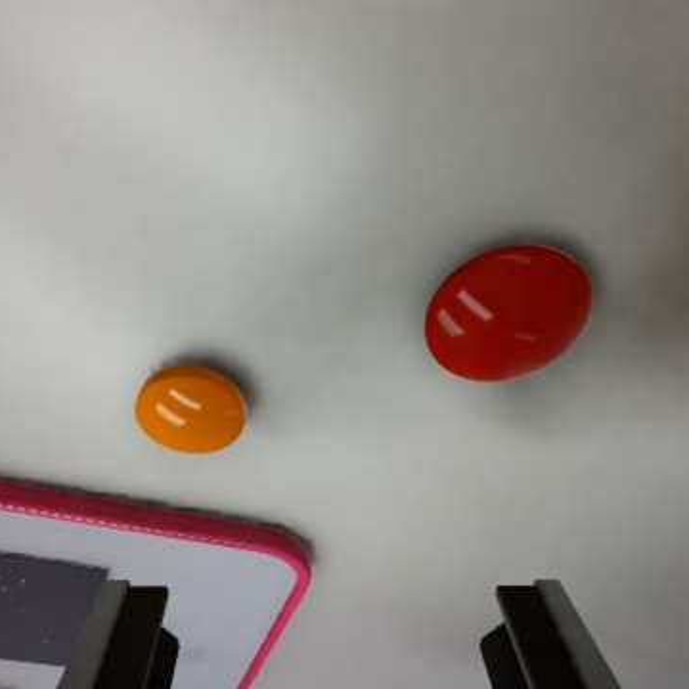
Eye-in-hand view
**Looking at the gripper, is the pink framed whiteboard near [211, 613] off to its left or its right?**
Left

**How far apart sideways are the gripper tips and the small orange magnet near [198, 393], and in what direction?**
3.3 cm left

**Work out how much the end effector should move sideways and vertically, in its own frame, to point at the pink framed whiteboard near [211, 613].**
4.3 cm left, 9.9 cm down

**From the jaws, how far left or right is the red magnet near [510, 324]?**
4.2 cm right

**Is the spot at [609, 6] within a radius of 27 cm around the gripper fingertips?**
Yes

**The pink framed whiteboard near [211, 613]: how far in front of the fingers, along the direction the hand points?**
5.7 cm

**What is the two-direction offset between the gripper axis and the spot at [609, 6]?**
4.7 cm right, 10.6 cm up

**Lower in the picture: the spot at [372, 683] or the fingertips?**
The spot at [372, 683]

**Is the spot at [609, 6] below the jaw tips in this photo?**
No

